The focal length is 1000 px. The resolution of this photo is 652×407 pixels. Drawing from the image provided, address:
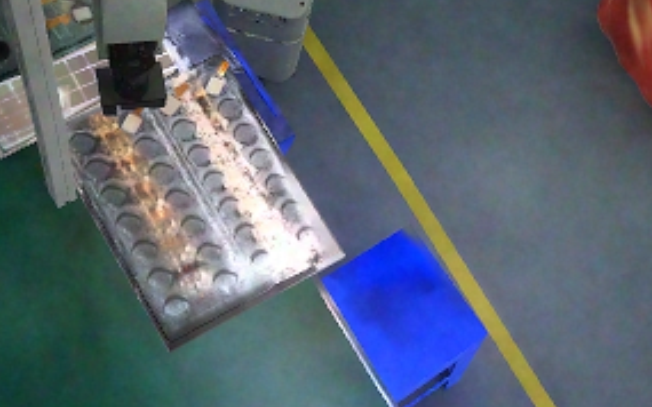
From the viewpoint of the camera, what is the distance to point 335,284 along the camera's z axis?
6.463 feet

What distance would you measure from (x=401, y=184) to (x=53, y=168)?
4.009 feet

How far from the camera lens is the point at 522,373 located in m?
2.440

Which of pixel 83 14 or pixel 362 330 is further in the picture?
pixel 362 330

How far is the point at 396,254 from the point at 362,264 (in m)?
0.074

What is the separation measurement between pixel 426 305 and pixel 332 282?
193mm

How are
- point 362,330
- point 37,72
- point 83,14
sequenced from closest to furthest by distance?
point 37,72, point 83,14, point 362,330

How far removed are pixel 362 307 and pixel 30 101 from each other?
0.851 m

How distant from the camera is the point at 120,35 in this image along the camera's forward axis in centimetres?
141.1

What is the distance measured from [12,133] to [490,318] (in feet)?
4.259

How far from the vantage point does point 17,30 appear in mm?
1123

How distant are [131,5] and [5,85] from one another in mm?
409

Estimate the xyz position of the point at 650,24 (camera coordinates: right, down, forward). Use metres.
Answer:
(0.847, -0.468, 2.598)

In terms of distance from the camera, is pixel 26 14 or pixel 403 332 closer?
pixel 26 14

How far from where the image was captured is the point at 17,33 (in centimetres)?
112.8

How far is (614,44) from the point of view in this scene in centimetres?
276.6

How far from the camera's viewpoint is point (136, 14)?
1.381m

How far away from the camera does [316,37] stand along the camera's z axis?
267.3 centimetres

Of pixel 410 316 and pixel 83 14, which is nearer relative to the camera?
pixel 83 14

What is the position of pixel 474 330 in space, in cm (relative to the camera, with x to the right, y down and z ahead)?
(29.6, 25.3, 198.3)

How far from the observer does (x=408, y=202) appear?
8.368ft

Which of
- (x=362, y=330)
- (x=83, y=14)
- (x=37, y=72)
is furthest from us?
(x=362, y=330)

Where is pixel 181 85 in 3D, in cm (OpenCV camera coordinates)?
(-24.4, -20.0, 172.8)
